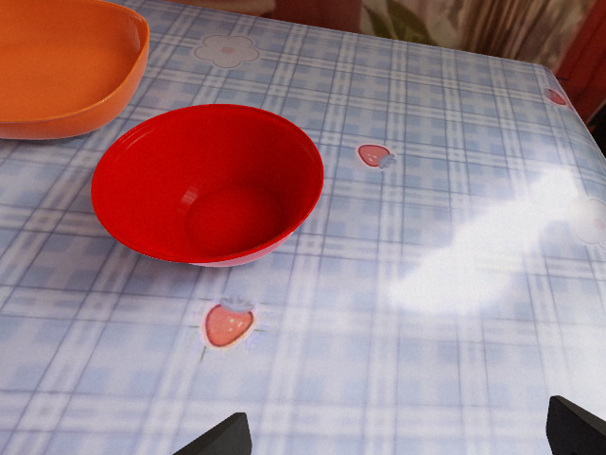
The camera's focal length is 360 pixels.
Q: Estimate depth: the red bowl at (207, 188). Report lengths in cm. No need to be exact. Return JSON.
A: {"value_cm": 26}
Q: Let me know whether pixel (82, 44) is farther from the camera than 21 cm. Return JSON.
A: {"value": true}
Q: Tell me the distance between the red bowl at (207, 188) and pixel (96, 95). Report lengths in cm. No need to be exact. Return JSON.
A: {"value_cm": 13}
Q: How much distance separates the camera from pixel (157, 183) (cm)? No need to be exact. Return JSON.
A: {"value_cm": 25}
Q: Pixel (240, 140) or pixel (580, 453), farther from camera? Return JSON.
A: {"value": "pixel (240, 140)"}
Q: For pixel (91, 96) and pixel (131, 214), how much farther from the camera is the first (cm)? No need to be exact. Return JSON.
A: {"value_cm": 10}
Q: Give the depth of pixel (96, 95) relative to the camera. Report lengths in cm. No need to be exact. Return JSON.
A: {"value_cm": 33}
